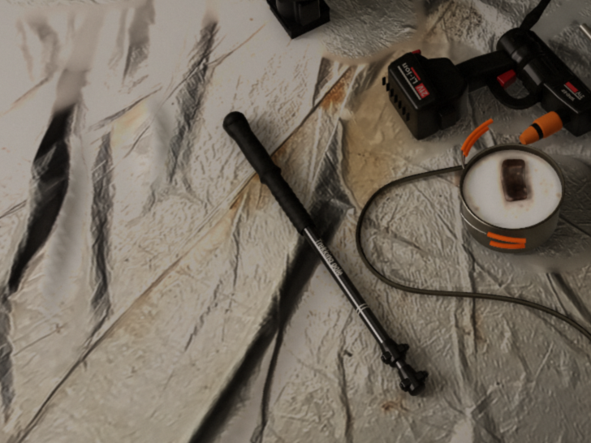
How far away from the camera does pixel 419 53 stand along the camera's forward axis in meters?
2.362

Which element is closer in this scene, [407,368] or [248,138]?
[407,368]

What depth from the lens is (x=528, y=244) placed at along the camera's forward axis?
2239mm

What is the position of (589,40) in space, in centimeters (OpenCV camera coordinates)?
(38.4, -23.7, 241.7)

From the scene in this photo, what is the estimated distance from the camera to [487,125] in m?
2.294

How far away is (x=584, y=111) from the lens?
2301mm

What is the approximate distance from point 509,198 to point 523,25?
0.265 meters

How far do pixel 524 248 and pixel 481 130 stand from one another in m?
0.164

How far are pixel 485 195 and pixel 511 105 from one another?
0.160m

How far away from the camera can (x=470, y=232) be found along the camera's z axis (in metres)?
2.268

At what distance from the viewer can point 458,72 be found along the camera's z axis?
2.338 m

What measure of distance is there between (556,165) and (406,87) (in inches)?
8.52

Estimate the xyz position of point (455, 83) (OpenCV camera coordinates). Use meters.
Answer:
(0.201, -0.174, 2.330)

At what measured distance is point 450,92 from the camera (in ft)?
7.617

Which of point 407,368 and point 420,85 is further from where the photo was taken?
point 420,85

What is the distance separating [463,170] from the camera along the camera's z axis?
88.58 inches

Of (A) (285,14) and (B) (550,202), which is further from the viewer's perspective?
(A) (285,14)
